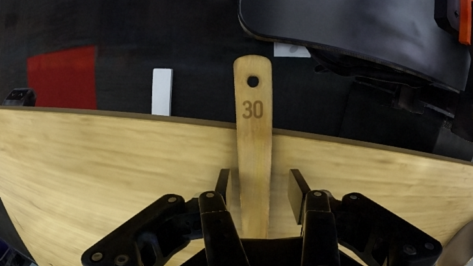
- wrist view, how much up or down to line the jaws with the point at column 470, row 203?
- To bring the jaws onto the point at column 470, row 203 vertically in the wrist view, the gripper should travel 2.4 inches down.
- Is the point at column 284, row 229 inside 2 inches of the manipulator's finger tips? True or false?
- false
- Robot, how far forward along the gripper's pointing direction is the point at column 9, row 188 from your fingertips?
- Moving straight along its axis, the tool tip reaches the level of the point at column 9, row 188 after 0.5 inches.
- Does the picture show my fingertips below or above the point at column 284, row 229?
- In the picture, the fingertips are above the point at column 284, row 229.
